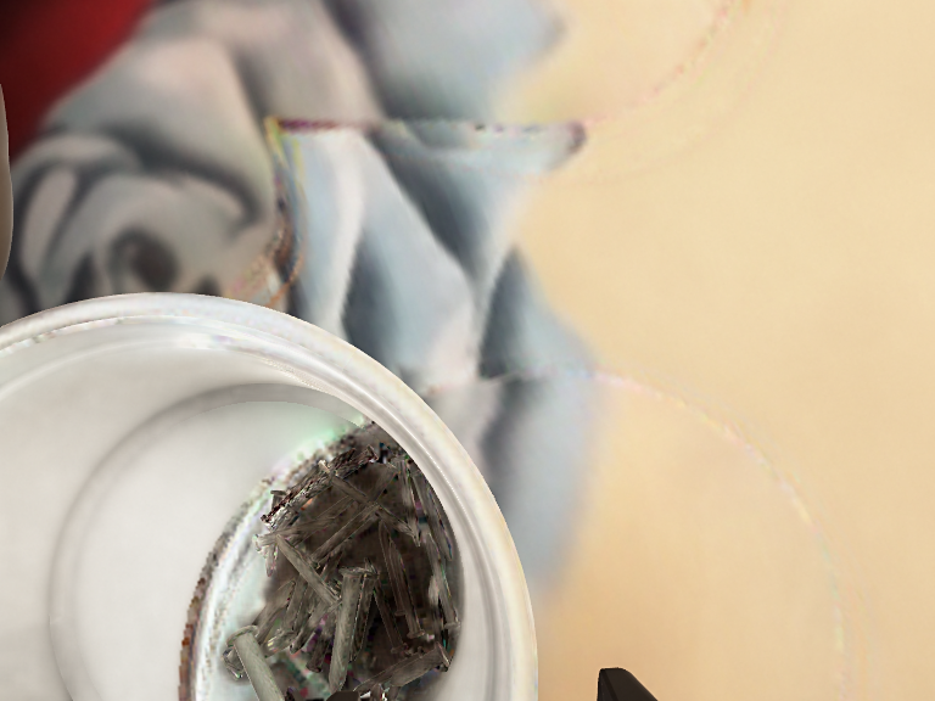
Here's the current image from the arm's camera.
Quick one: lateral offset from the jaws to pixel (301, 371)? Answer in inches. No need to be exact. 1 inch to the left
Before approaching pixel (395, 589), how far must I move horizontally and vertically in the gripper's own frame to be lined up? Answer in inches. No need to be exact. 1 inch to the left, then 2 inches down
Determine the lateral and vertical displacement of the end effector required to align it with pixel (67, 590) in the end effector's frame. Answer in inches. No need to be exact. 4 inches to the left, then 2 inches down
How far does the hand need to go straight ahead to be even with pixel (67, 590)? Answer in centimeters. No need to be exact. 10 centimeters
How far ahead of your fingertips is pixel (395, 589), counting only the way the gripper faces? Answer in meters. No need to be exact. 0.09 meters
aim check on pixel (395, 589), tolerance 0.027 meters No
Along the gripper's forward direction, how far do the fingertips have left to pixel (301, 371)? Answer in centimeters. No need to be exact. 7 centimeters
